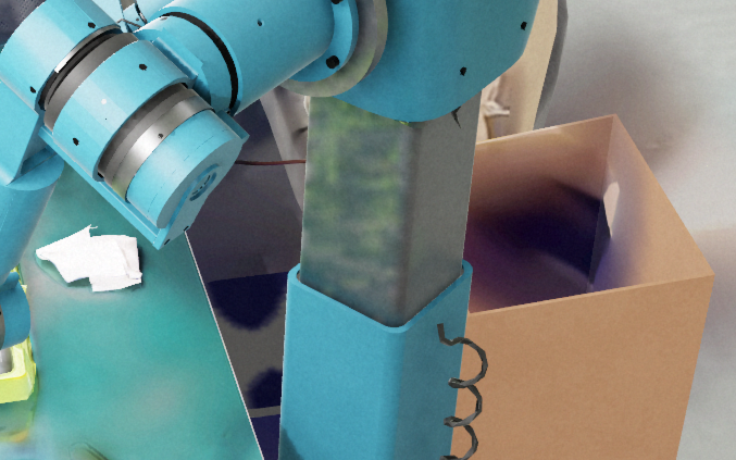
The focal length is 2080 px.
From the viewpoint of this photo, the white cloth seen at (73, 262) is 2.19 metres away.
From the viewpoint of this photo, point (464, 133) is 1.97 metres away.
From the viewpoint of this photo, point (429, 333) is 2.07 metres away.
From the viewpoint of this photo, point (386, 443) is 2.10 metres away.
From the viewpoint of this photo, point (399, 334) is 2.02 metres away.
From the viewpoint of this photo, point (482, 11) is 1.81 metres away.
